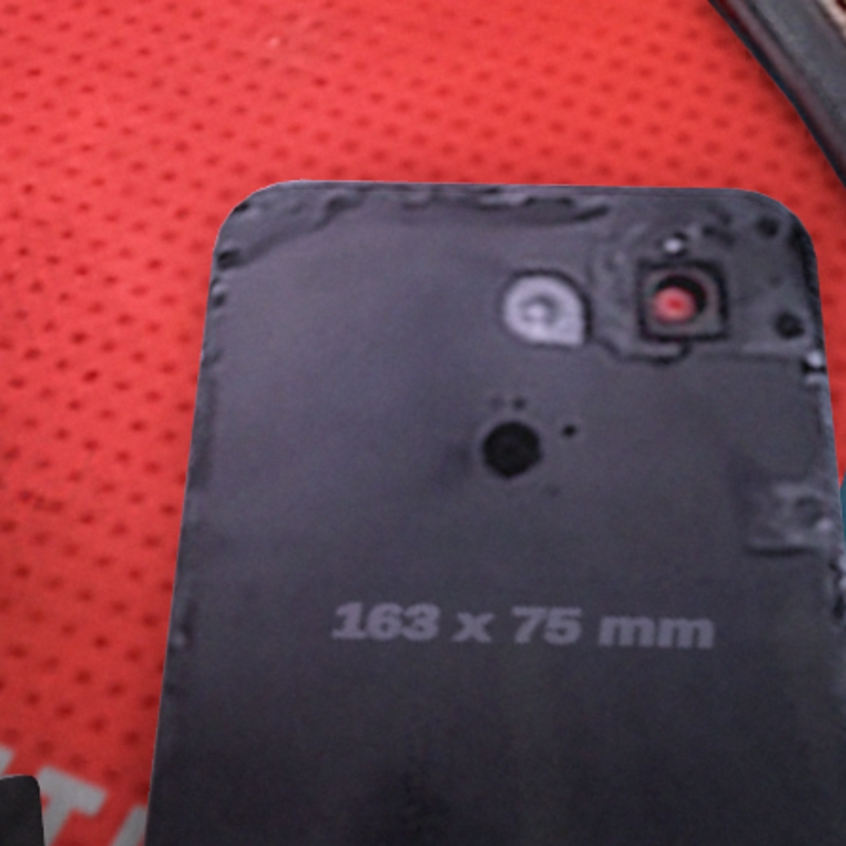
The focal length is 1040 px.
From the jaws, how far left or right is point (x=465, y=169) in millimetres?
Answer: Left: 8 millimeters
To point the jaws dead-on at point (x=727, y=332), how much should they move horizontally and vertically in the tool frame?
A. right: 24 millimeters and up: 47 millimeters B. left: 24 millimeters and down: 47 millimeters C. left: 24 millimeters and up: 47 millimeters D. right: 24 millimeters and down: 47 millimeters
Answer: A
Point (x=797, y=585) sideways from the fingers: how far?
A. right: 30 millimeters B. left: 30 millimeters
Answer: A
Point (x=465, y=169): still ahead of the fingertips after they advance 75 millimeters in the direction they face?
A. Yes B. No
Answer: B
